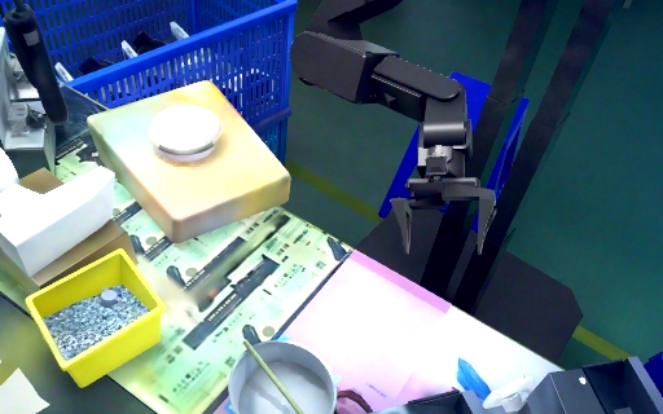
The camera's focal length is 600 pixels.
Input: In this picture, how far from the camera is the blue plastic crate at (235, 22)?
Output: 1.523 m
Input: Which one is closer to the lens, the spot at (240, 217) or the yellow box at (110, 264), in this image?
Output: the yellow box at (110, 264)
Input: What is the range offset of the spot at (102, 65) behind the spot at (200, 158)?
Output: 0.790 m
